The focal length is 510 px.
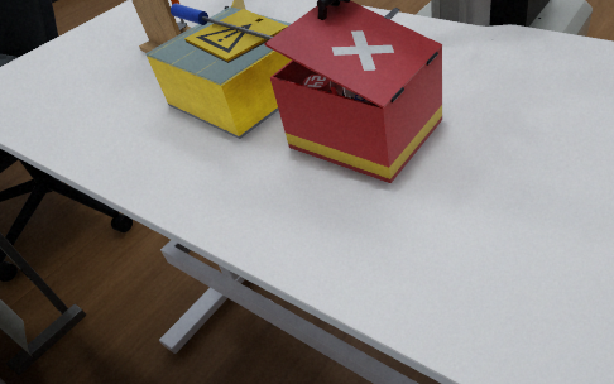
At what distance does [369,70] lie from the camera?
1.813 ft

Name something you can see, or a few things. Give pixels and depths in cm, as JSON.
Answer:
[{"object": "box", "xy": [393, 58], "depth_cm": 56.6}, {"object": "wooden stand", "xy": [158, 30], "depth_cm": 90.8}, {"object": "sign", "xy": [221, 37], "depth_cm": 73.1}]

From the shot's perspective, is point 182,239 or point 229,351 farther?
point 229,351

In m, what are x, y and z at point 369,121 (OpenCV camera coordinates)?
(0.069, -0.076, 0.548)

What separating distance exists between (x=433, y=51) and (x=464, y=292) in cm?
27.9

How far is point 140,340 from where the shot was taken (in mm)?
1407

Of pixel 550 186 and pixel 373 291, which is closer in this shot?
pixel 373 291

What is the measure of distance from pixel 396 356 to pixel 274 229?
0.201 metres

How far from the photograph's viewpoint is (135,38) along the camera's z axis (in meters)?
1.006

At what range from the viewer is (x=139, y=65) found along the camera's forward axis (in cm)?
92.4

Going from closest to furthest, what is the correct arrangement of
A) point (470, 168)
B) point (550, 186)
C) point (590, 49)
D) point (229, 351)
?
point (550, 186)
point (470, 168)
point (590, 49)
point (229, 351)

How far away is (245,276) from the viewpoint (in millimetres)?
553

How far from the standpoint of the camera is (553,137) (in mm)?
600

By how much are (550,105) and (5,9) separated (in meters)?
1.555

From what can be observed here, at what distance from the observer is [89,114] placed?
0.832 metres

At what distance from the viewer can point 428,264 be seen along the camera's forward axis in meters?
0.504

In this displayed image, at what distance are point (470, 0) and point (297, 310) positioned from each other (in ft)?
2.970

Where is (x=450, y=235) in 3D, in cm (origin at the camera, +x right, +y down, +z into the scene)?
(15.1, 4.6, 52.5)
